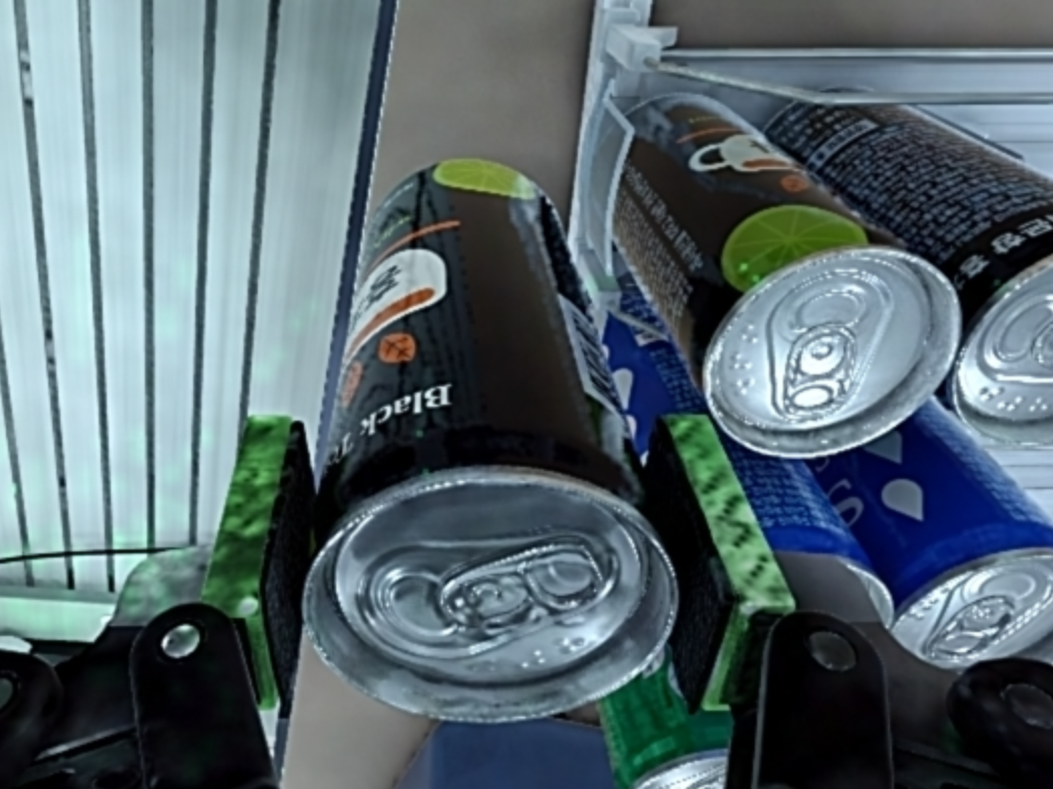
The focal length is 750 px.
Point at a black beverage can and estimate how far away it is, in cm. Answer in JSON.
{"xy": [478, 337], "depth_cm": 11.7}
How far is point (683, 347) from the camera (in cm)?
17.0
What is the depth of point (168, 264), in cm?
43.6
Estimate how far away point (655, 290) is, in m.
0.19
